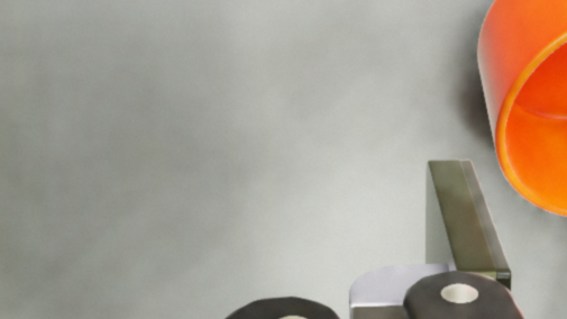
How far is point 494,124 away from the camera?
0.757 ft

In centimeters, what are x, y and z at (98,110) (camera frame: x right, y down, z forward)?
(-4.3, -1.1, 27.0)

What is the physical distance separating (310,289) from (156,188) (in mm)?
46

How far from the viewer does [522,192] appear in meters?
0.241

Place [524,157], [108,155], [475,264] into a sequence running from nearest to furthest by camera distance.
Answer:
[475,264] → [524,157] → [108,155]

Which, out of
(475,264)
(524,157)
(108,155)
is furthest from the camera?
(108,155)

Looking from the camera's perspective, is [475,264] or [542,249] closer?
[475,264]

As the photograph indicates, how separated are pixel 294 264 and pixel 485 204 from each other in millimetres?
141

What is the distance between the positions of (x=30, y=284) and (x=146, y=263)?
0.029m

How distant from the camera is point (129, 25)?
263 mm

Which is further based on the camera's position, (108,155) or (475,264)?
(108,155)

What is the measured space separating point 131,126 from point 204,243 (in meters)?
0.035

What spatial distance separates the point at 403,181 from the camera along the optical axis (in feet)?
0.912

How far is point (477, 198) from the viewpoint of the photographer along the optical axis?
0.151 metres

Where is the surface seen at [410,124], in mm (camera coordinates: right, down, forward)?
(30, -8, 272)

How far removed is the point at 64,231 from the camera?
28.2cm

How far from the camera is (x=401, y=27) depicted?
0.263 m

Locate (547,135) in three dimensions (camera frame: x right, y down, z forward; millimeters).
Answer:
(61, -6, 262)

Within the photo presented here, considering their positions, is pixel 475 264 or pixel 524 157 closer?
pixel 475 264

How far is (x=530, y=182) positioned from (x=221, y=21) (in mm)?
78

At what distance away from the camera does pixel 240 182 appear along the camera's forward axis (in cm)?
27.8

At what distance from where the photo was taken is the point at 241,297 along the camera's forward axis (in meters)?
0.290

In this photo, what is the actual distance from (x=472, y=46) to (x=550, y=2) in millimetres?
41
